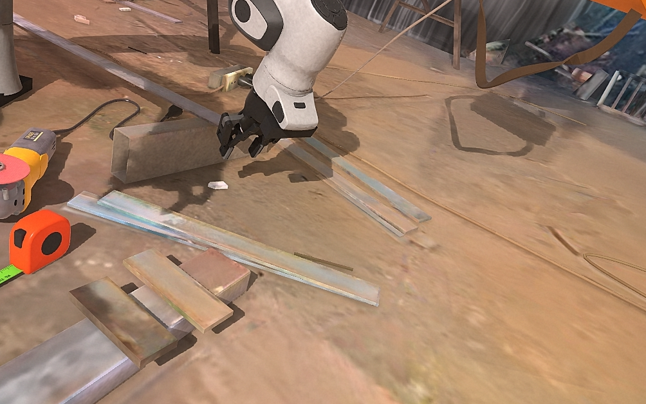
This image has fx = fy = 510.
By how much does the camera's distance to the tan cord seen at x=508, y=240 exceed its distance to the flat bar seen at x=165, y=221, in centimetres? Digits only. 30.4
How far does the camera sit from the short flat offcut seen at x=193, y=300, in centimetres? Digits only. 64.4
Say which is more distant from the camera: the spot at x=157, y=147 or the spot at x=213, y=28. spot at x=213, y=28
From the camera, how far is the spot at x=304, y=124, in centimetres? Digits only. 79.3
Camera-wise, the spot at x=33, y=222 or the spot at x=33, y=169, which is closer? spot at x=33, y=222
